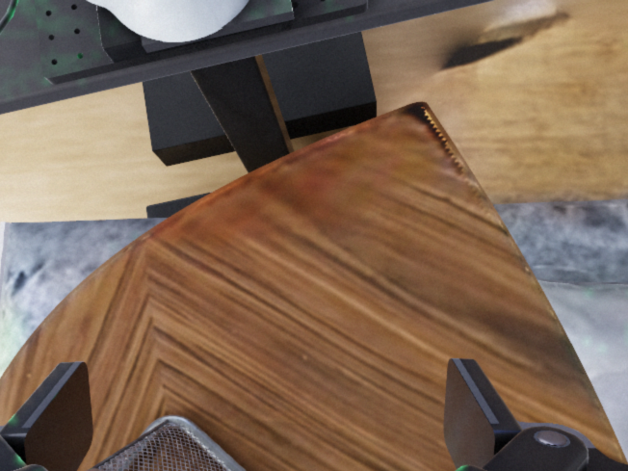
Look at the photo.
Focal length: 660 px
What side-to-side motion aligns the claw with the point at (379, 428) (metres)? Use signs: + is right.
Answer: 0.050
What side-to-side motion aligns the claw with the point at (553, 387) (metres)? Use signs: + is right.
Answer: 0.135
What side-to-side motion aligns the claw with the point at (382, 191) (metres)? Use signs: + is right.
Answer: 0.054
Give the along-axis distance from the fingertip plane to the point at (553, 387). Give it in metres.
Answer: 0.145
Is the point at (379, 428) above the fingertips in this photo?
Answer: no
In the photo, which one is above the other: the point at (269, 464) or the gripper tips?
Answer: the gripper tips
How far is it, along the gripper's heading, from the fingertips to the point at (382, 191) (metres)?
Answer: 0.199
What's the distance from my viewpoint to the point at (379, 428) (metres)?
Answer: 0.337
